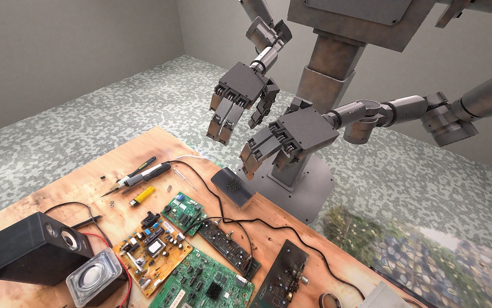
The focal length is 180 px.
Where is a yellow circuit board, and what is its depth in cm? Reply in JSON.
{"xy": [146, 258], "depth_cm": 45.5}
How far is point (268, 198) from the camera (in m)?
0.969
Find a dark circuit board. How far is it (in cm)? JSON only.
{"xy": [285, 274], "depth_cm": 45.3}
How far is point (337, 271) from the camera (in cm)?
47.0
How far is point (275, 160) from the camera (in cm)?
38.9
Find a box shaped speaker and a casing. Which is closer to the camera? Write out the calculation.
Box shaped speaker: at (83, 291), depth ≈ 35.7 cm
Casing: at (235, 186), depth ≈ 53.7 cm
Compare the depths: 35.7 < 53.7
Closer: box shaped speaker
